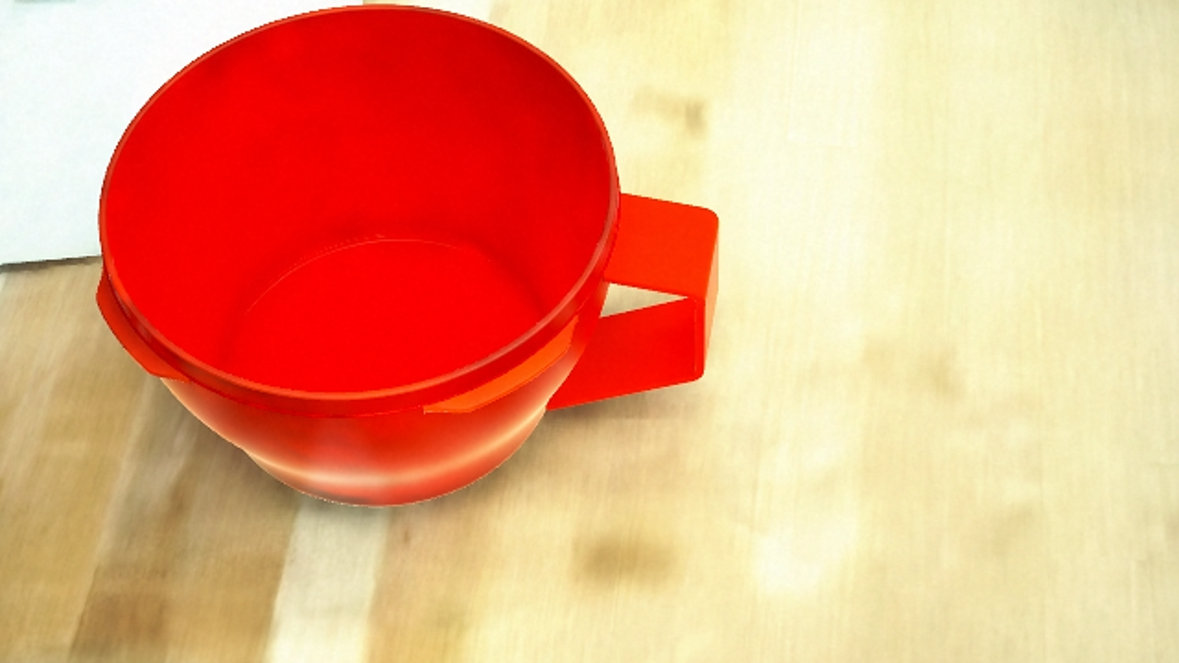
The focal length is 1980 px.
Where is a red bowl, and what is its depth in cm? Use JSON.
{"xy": [374, 271], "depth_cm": 60.6}
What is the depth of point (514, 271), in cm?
60.2
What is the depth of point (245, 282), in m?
0.59
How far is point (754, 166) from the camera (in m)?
0.63
